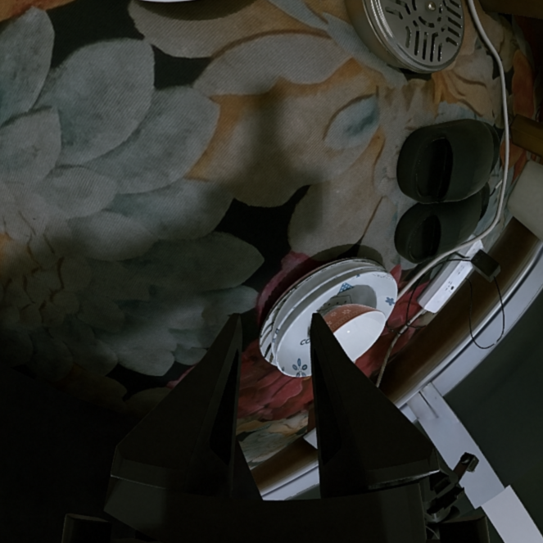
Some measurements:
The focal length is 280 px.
What distance separates the white power strip at (449, 280) from the camera? Tell me briefly.
About 44.9 centimetres from the camera.

Verify: the white power cord at (505, 161) has smaller depth from the camera than the black slipper at (454, 151).
no

In terms of distance to the camera, which is greater: the cream tall container at (536, 194) or the slotted tin lid at (423, 10)? Tell me briefly.
My answer is the cream tall container.

Give the depth of the spot at (157, 36) relative to the camera. Tell me briefly.
Approximately 12.9 centimetres.

How far back from the lens is the spot at (47, 337)? Tell me briefly.
Roughly 22.8 centimetres from the viewpoint.

how far between the white power cord at (505, 161) and the black slipper at (454, 151)
Tell me briefly.
Around 20.4 centimetres, point to point.

